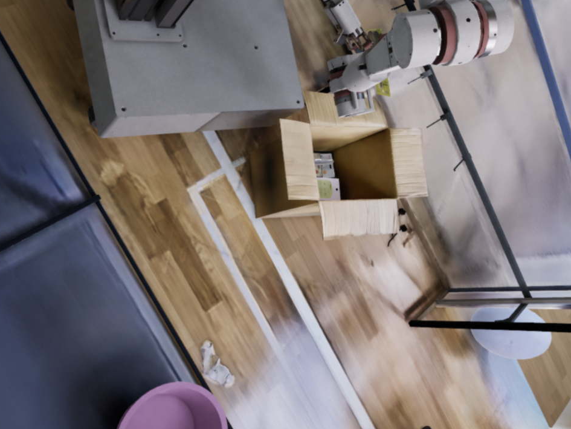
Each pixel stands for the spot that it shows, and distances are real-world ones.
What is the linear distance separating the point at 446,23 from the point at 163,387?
1121 mm

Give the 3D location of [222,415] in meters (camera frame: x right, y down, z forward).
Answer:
(-0.179, 0.568, 1.482)

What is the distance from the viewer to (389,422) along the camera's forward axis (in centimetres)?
208.6

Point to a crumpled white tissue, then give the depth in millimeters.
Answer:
(218, 373), 1725 millimeters

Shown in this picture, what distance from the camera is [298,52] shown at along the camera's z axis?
6.892 feet

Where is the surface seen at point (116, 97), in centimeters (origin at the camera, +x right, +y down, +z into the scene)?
(-40.9, -28.3, 127.7)

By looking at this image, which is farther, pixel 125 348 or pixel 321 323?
pixel 321 323

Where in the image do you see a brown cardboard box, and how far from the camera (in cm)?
(398, 171), 174.2 cm

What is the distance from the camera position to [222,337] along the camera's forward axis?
1764mm

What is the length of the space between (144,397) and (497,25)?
117.9cm

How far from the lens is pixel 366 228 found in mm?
1651

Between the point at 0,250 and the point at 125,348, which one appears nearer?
the point at 0,250

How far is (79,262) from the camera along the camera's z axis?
1.460 meters

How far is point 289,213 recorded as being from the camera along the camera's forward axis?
185.2 centimetres

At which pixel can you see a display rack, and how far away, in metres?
[491, 299], 2.048 metres

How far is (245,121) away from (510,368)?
71.53 inches

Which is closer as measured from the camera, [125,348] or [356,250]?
[125,348]

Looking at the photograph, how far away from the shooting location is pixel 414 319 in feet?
7.319

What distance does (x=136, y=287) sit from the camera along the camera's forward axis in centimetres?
153.2

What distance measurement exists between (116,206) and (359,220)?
756 mm
